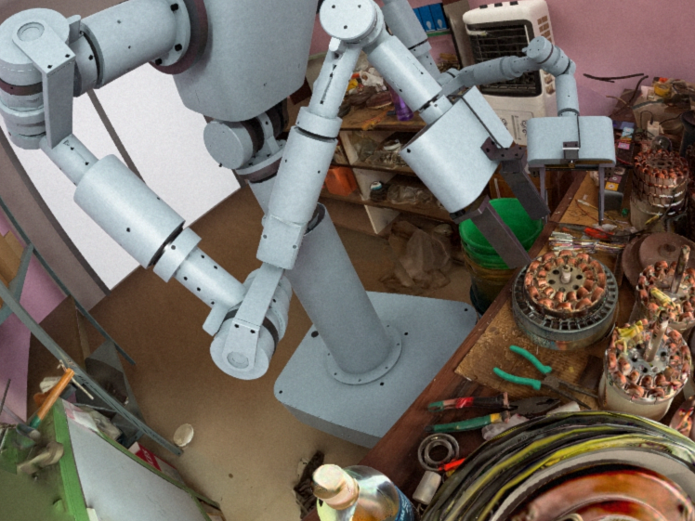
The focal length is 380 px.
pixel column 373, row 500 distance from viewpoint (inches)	11.8
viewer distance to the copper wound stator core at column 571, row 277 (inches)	21.2
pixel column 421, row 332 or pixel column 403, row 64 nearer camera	pixel column 403, row 64
